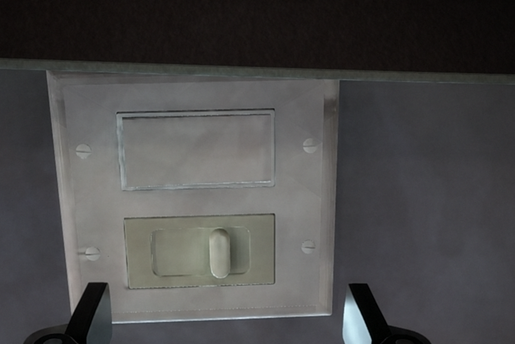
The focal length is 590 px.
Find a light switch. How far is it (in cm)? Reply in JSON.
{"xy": [237, 141], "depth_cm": 25.2}
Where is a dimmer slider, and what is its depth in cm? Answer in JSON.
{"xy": [218, 253], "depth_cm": 25.9}
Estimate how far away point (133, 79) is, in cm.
24.4
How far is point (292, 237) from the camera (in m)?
0.266
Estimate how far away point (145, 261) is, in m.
0.265
